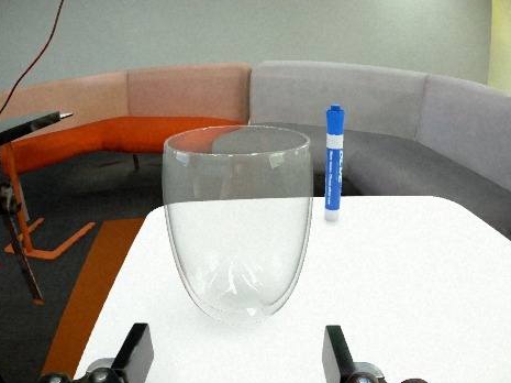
Could you say whether the clear glass or the blue marker at column 333, row 201 is closer to the end effector tips? Closest is the clear glass.
Operator question: is the surface at column 395, row 356 to the gripper's left in this view? Write 1 for yes and 0 for no. 0
If the gripper were to line up with the surface at column 145, row 250, would it shift left or right? Left, as far as I can tell.
In the tool frame, what's the up-or-down component of the offset to the surface at column 395, row 356 from the tool axis? Answer in cm. A correction of 3.2 cm down.
With 5 cm more along my pointing direction, would I still be short of the surface at column 142, row 263? Write 1 for yes and 0 for no. 1
